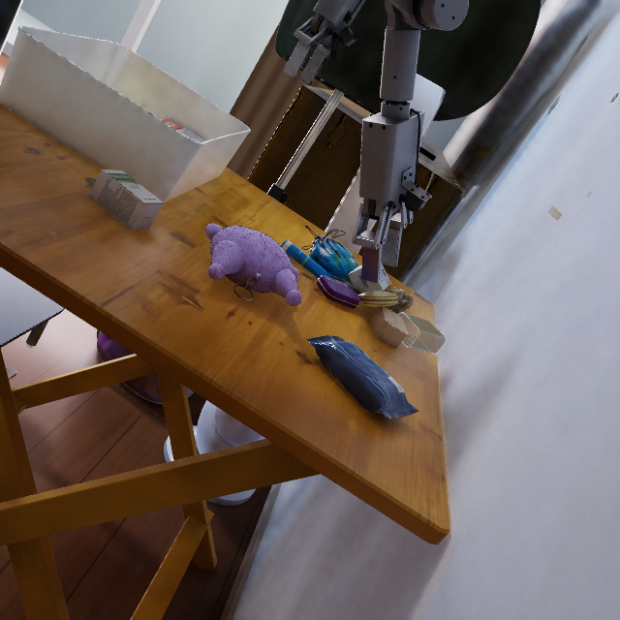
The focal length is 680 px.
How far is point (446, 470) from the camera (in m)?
0.642
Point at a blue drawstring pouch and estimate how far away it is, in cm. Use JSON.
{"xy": [328, 251], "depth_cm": 93.4}
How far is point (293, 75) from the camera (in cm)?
113.1
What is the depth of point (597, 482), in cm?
40.1
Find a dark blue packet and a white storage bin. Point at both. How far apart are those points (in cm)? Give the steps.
Dark blue packet: at (349, 373), depth ≈ 65.1 cm
White storage bin: at (41, 84), depth ≈ 76.4 cm
Difference in the image plane ≈ 46.4 cm
Depth difference = 76.4 - 65.1 = 11.3 cm
Total distance = √(difference in the image plane² + depth difference²) = √(46.4² + 11.3²) = 47.8 cm
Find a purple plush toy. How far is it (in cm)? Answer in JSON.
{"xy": [239, 244], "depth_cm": 70.2}
